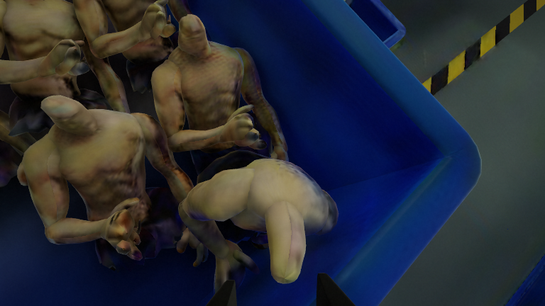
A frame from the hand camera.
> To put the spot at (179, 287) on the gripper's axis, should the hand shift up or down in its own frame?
down
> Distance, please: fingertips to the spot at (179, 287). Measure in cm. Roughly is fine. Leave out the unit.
15
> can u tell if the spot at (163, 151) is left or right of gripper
left
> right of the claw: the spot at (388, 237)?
yes
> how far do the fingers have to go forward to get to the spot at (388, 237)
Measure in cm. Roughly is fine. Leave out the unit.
3
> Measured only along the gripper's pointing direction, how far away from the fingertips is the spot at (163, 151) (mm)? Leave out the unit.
107
